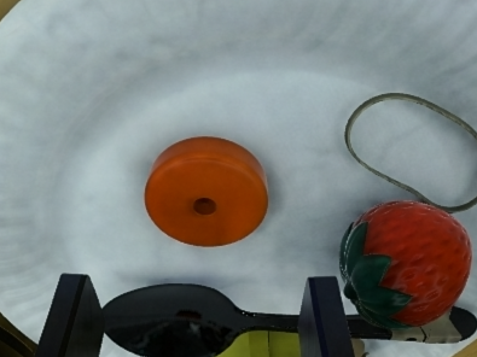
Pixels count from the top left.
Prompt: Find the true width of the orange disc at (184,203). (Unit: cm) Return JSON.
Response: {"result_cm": 3.5}

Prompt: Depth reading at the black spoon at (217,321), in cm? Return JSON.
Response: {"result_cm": 14.8}

